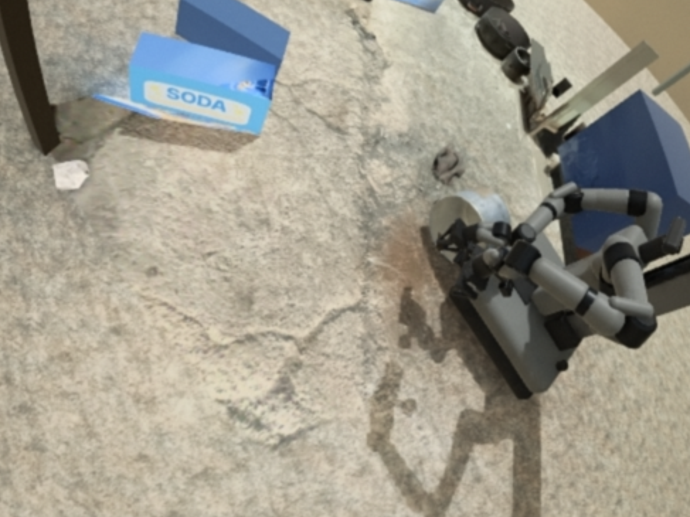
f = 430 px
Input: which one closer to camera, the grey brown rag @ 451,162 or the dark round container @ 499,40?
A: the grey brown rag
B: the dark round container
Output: A: the grey brown rag
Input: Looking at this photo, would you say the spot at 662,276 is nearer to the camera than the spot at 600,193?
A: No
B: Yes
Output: B: Yes
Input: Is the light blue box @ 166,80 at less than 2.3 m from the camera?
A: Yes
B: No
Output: A: Yes
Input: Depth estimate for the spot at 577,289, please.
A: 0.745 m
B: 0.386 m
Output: A: 0.745 m
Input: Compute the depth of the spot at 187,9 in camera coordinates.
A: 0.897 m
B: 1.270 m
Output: B: 1.270 m
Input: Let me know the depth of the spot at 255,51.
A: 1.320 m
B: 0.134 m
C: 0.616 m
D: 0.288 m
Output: A: 1.320 m
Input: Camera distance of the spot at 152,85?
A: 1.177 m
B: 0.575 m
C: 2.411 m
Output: A: 1.177 m
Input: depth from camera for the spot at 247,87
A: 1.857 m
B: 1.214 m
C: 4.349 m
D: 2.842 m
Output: B: 1.214 m
